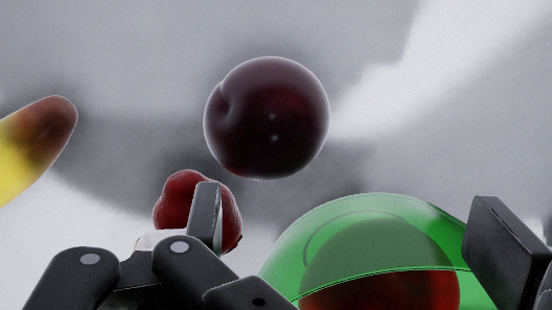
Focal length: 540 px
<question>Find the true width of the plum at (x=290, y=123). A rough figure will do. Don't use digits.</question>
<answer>Two inches</answer>
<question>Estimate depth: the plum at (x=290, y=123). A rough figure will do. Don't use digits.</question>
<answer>Eight inches</answer>
